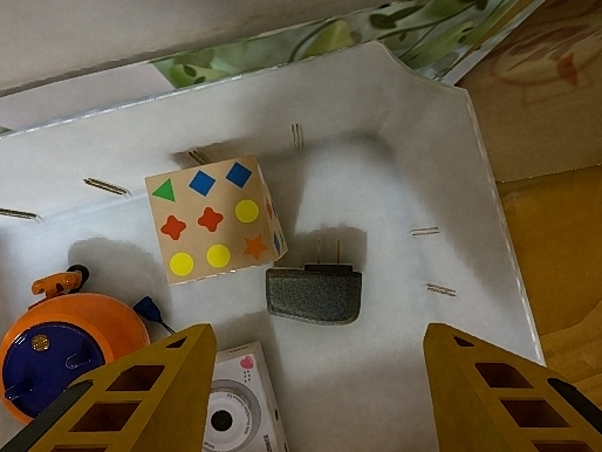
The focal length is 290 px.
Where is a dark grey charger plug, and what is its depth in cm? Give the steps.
Position in the image: (341, 306)
Edges: (266, 282), (361, 282)
Span in the image = 361 − 266 = 95 px
Physical span ≈ 5.9 cm
Distance = focal length × physical span / span in the image = 290 × 5.9 / 95 = 18.0 cm
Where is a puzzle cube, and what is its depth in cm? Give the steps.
Position in the image: (192, 214)
Edges: (157, 232), (273, 206)
Span in the image = √((273 − 157)² + (232 − 206)²) = 119 px
Physical span ≈ 6.0 cm
Distance = focal length × physical span / span in the image = 290 × 6.0 / 119 = 14.6 cm
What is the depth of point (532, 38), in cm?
16.7
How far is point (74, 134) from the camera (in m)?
0.121
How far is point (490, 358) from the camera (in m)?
0.082
